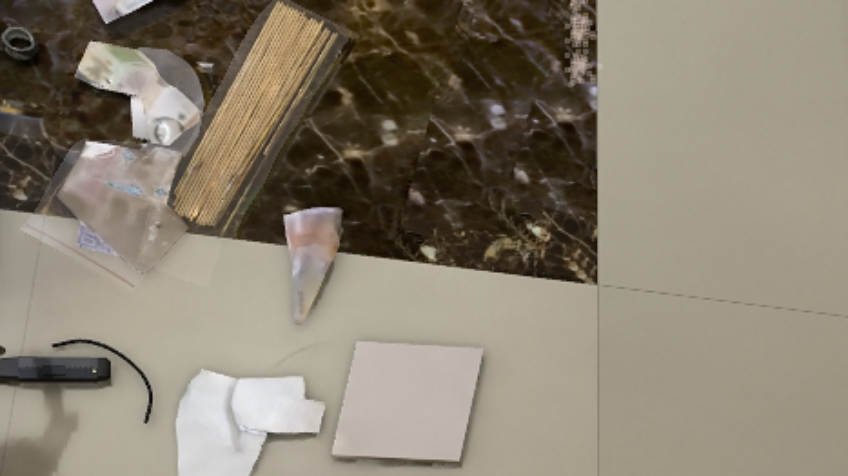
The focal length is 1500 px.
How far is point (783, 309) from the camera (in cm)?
175.3
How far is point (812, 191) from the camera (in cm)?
183.3
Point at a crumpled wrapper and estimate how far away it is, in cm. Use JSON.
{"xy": [169, 111], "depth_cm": 163.8}
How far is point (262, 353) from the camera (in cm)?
156.4
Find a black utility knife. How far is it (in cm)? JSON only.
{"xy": [22, 369], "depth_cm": 147.9}
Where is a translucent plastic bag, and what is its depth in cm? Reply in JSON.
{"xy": [98, 204], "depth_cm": 156.8}
